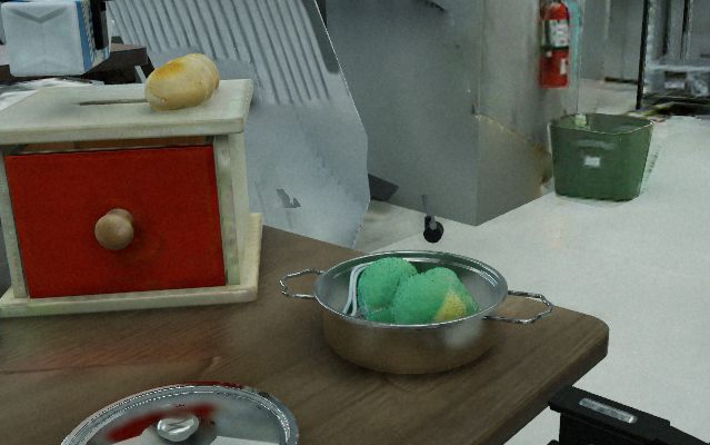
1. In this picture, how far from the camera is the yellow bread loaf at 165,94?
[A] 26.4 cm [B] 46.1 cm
B
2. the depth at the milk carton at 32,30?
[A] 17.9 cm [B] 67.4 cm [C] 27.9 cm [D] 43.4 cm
D
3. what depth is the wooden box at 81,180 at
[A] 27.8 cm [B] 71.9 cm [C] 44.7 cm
C
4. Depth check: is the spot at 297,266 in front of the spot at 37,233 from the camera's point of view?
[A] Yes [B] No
B
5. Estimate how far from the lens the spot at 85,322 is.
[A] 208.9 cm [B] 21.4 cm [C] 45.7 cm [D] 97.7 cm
C
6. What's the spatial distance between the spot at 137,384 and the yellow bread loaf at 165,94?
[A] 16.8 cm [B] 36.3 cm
A
